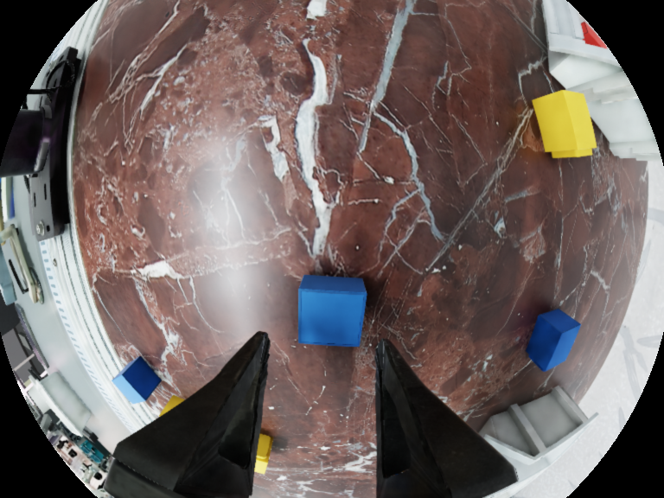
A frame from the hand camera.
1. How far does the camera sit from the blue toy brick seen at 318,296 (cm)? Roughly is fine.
11 centimeters.
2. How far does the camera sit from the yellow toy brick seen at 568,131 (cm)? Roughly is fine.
8 centimeters.
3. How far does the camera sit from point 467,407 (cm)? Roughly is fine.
16 centimeters.
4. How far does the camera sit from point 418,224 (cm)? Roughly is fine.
12 centimeters.
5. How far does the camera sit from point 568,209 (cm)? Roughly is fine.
12 centimeters.
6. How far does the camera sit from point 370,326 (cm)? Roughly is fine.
14 centimeters.
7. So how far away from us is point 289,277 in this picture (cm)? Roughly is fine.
13 centimeters.
